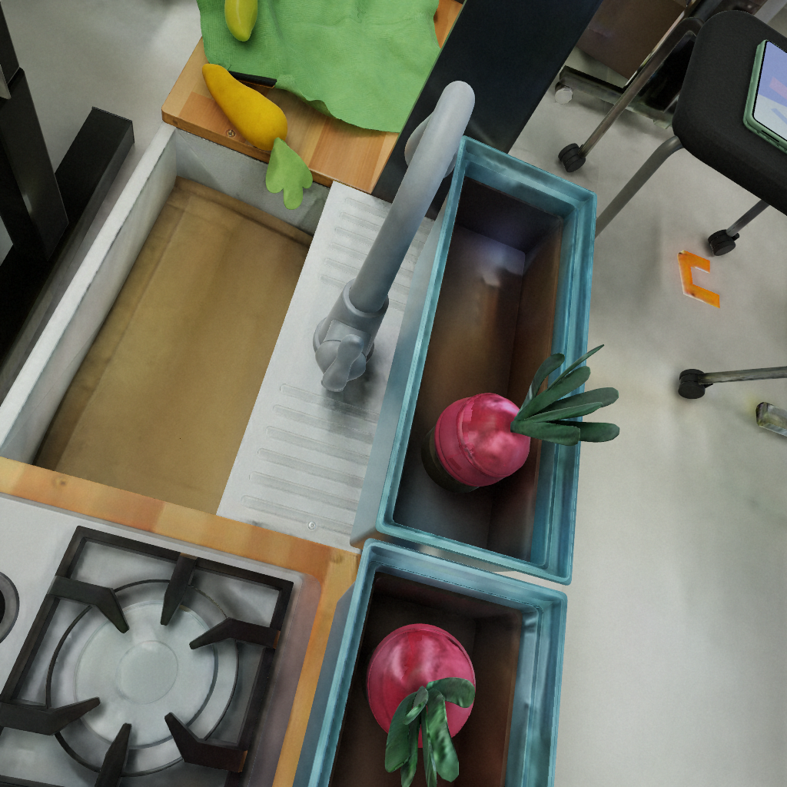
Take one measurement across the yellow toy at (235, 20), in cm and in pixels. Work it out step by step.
True span ≈ 2.8 cm
Edge pixels: (225, 20), (255, 20)
Span in the image = 255 − 225 = 30 px
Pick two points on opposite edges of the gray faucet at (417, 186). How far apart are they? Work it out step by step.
True span ≈ 15.3 cm
Edge pixels: (369, 312), (459, 80)
Span in the image = √((459 − 369)² + (312 − 80)²) = 249 px
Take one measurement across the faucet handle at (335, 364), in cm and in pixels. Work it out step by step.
True span ≈ 3.4 cm
Edge pixels: (319, 368), (365, 358)
Span in the image = √((365 − 319)² + (368 − 358)²) = 47 px
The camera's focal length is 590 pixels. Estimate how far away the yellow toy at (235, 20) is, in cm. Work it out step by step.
Depth = focal length × true span / span in the image = 590 × 2.8 / 30 = 55.1 cm
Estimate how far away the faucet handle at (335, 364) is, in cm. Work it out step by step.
Depth = focal length × true span / span in the image = 590 × 3.4 / 47 = 42.7 cm
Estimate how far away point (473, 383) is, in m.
0.384
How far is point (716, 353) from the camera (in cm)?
146.5
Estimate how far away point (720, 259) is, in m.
1.612
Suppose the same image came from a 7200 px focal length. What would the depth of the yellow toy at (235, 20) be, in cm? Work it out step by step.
Depth = focal length × true span / span in the image = 7200 × 2.8 / 30 = 672.0 cm
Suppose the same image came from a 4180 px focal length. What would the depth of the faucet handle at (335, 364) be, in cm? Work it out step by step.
Depth = focal length × true span / span in the image = 4180 × 3.4 / 47 = 302.4 cm
